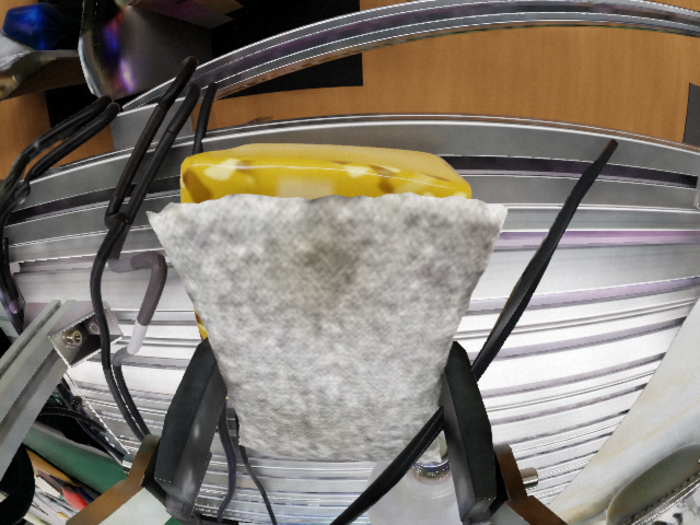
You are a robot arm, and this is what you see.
- Let me know the depth of pixel <171, 331>. Tell me briefly.
- Depth: 0.19 m.
- How big is the depth gap between pixel <607, 270> and pixel <201, 133>? Answer in a sentence.
- The gap is 0.03 m.
- Pixel <53, 162> — depth? Tell me briefly.
- Looks like 0.15 m.
